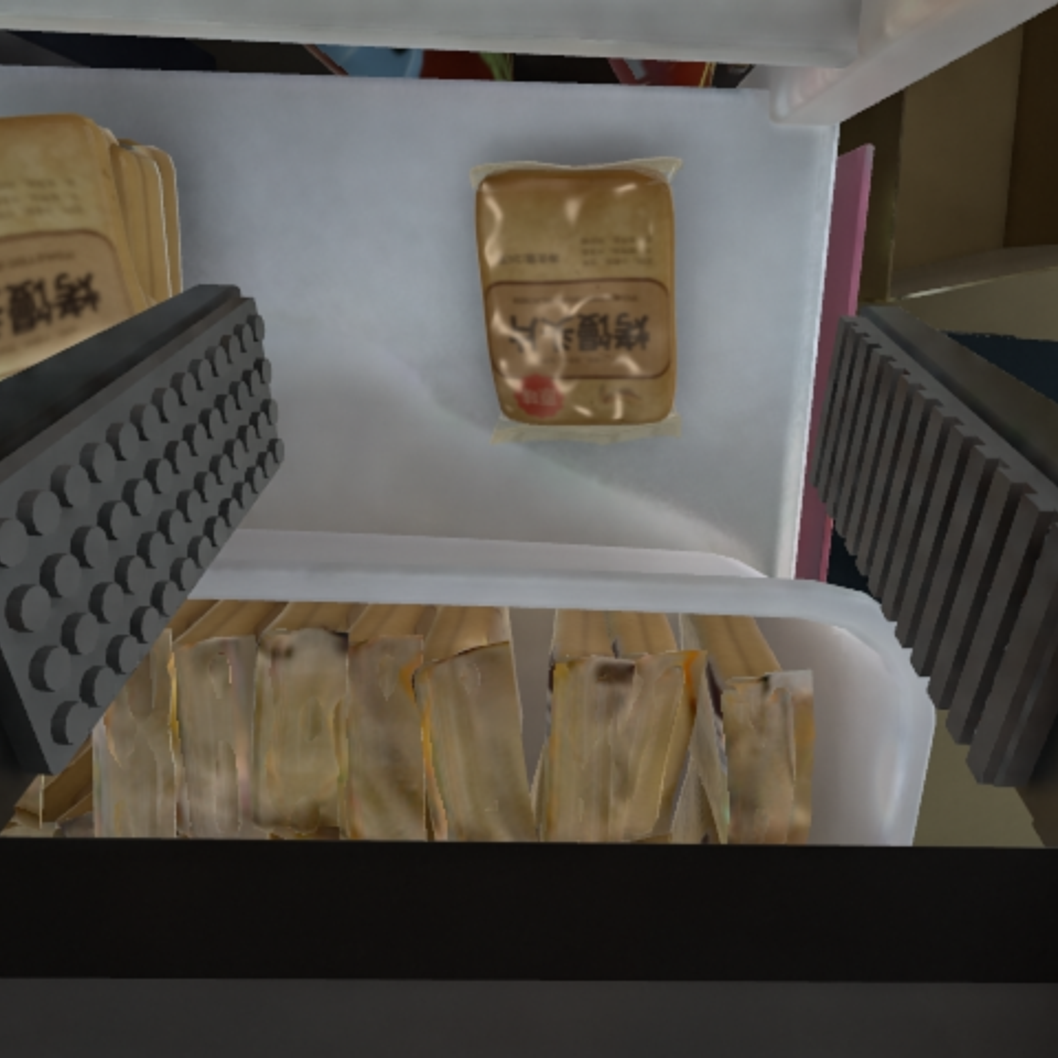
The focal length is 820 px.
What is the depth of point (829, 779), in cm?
22.1
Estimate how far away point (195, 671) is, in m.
0.196
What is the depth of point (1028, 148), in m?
1.163
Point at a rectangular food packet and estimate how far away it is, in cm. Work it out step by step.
Position in the image: (583, 252)
Opposite edges: (576, 165), (584, 442)
Size in the image = sqrt((584 - 576)^2 + (442 - 165)^2) = 277 px
Actual size ≈ 7.4 cm
Depth = focal length * actual size / size in the image = 820 * 7.4 / 277 = 21.9 cm
